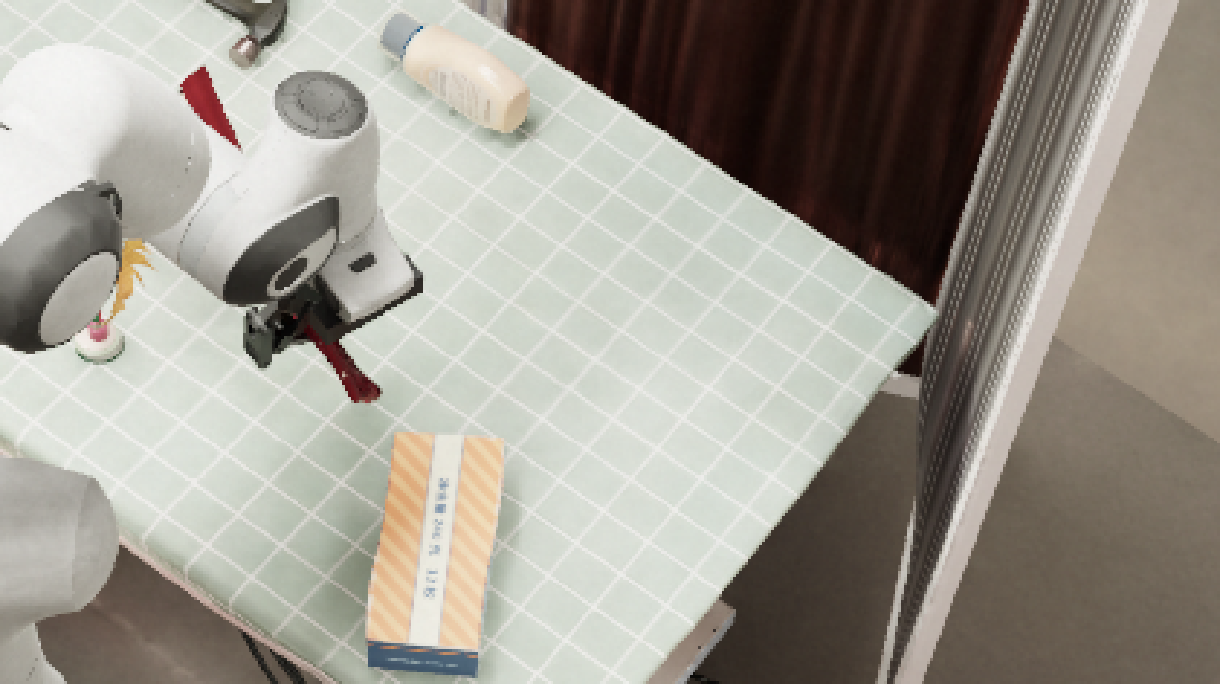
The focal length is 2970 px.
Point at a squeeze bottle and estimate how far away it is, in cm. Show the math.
Pixel: (456, 82)
Edges: (408, 38), (525, 115)
Span in pixels = √((525 - 408)² + (115 - 38)²) = 140 px
Physical span ≈ 12.7 cm
Depth = focal length · physical span / span in pixels = 2970 · 12.7 / 140 = 269.4 cm
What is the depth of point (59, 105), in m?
1.830
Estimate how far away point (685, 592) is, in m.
2.467
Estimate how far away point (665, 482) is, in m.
2.519
